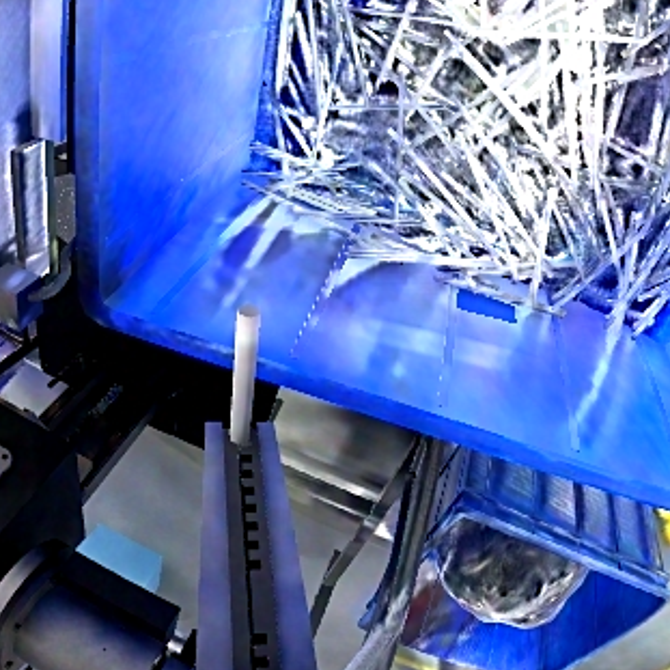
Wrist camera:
- the depth at the thin straight tube located at (240, 425)? I need it in mm.
- About 105mm from the camera.
- Camera-to-spot at pixel (477, 470) range? I need it in mm.
- Around 1075mm.
- How far from the spot at pixel (569, 427) is the thin straight tube located at (240, 425)? I need it in mm.
- Straight line: 267mm.
- Of the spot at pixel (130, 597) and the spot at pixel (569, 427), which sits deeper in the scene?
- The spot at pixel (130, 597) is the more distant one.
- the depth at the spot at pixel (436, 259)? I need it in mm.
- The depth is 389mm.
- Any idea how far the spot at pixel (98, 291) is from the spot at pixel (78, 24)? I need it in mm.
- roughly 157mm
- What is the depth value of the spot at pixel (78, 24)? I need it in mm.
- Looks like 208mm.
